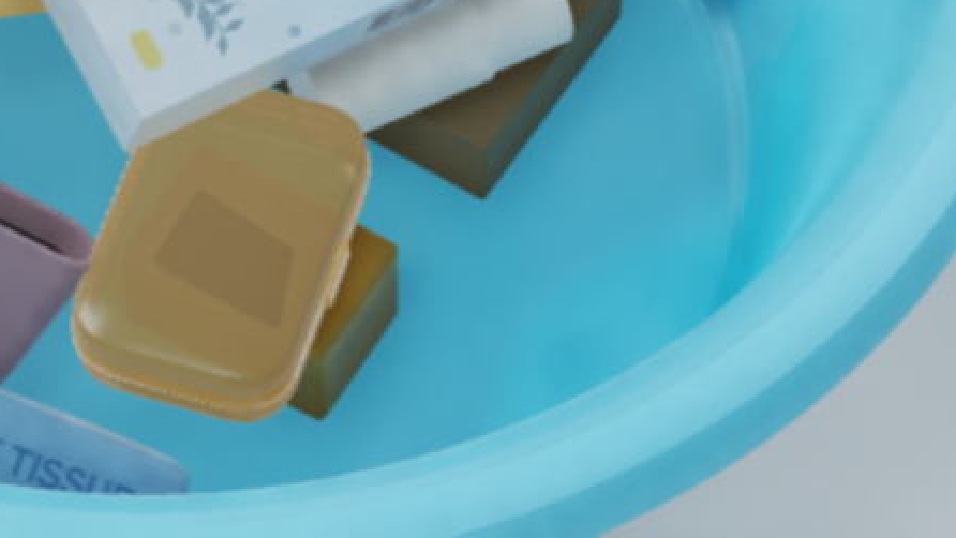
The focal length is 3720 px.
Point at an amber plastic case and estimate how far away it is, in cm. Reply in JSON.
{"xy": [239, 213], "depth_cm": 69.4}
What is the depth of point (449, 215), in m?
0.746
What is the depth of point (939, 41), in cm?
62.6
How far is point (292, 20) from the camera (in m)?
0.695
